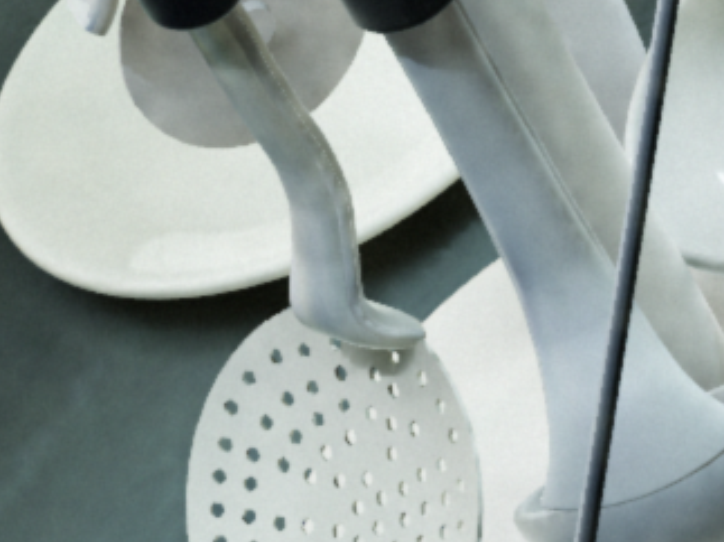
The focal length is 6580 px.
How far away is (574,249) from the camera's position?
83.4 centimetres

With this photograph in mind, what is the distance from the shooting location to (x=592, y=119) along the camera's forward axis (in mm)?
859

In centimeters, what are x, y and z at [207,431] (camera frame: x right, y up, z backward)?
(-2.1, -2.2, -88.8)

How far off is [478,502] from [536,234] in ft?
0.13

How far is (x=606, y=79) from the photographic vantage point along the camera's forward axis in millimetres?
908

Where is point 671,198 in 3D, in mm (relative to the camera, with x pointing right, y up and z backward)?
(42, 10, -900)

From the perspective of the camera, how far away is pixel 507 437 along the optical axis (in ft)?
3.02

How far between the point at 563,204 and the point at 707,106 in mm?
82

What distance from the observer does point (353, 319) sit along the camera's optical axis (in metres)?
0.85

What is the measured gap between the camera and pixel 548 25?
851 millimetres

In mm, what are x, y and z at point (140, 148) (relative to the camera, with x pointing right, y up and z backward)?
(-34, 19, -1021)

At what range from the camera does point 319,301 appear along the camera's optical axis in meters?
0.86

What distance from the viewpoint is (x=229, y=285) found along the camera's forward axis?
97.6 cm

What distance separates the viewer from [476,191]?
82.8cm
